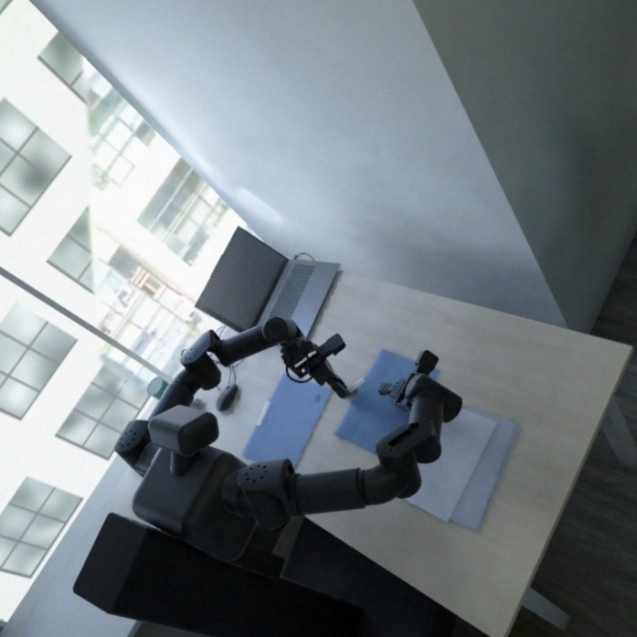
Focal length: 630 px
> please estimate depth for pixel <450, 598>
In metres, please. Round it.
around 1.6 m
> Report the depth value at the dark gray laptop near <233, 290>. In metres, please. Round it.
around 2.4 m
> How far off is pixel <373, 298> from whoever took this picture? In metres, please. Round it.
around 2.2 m
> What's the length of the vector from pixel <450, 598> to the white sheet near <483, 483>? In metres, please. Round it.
around 0.3 m
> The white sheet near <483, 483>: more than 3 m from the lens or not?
no
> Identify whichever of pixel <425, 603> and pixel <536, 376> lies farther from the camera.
pixel <425, 603>
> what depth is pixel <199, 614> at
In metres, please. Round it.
around 1.5 m
